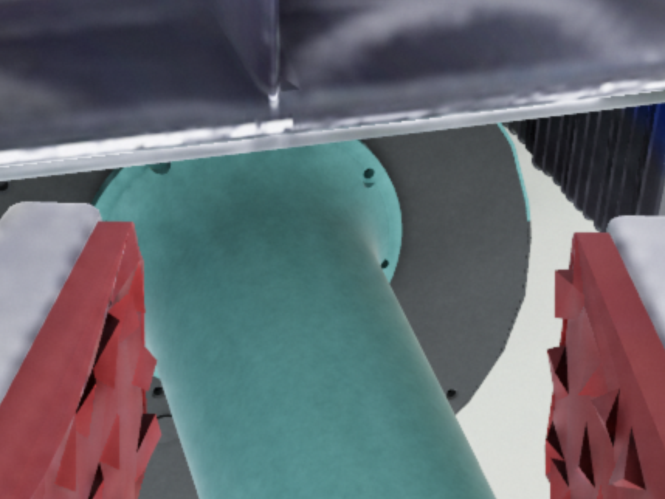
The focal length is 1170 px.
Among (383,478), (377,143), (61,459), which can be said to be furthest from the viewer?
(377,143)

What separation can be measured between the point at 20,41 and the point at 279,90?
2.5 cm

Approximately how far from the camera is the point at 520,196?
94.9 cm

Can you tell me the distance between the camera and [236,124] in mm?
106

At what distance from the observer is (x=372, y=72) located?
10.9 centimetres

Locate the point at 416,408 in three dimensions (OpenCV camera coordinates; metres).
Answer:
(0.046, 0.088, 0.649)

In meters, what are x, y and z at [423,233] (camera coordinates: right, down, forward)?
(0.074, -0.013, 0.942)

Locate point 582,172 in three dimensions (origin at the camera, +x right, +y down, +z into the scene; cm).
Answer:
(20.8, -6.4, 97.3)

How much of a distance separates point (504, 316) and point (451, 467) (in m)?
0.413

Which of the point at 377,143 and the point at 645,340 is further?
the point at 377,143

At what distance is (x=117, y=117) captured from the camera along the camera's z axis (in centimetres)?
10.3

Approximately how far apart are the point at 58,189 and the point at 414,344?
0.283m

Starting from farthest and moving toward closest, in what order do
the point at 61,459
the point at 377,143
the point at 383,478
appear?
the point at 377,143
the point at 383,478
the point at 61,459

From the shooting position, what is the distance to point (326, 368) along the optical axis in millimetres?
661

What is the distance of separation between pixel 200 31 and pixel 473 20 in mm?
27

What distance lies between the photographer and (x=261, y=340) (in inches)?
27.19

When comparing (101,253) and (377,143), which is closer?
(101,253)

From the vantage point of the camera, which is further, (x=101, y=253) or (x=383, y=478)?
(x=383, y=478)

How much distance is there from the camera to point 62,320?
57 millimetres

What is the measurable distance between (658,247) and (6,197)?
79.6cm

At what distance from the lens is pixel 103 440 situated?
61 mm

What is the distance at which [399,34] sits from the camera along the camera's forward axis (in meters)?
0.114
